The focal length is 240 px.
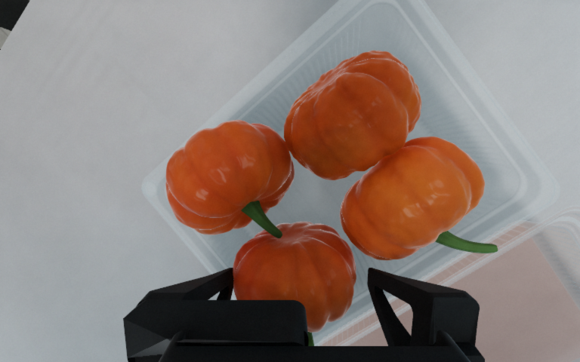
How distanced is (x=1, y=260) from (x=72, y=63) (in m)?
0.23

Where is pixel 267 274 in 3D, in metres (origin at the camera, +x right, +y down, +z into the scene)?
(-0.013, 0.055, 0.143)

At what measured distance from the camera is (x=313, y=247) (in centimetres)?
15.4

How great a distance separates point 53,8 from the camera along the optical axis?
0.22 metres

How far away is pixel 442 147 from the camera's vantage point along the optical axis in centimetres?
13.5

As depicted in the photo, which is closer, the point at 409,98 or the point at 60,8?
the point at 409,98

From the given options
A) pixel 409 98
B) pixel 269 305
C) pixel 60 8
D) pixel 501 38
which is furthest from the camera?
pixel 60 8

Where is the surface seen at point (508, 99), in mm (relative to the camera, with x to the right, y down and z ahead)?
(170, -64, 190)

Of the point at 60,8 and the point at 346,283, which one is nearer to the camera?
the point at 346,283

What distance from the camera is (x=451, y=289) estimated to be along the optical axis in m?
0.11

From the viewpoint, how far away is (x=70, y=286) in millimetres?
263

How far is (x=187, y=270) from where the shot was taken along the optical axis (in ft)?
0.80

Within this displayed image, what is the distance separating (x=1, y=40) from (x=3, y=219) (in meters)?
1.33

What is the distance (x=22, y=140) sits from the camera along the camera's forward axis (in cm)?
24.2

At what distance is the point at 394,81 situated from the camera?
4.86 inches

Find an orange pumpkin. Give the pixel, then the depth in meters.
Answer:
(246, 172), 0.139 meters

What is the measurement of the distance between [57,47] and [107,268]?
21.7 centimetres

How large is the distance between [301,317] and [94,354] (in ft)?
1.05
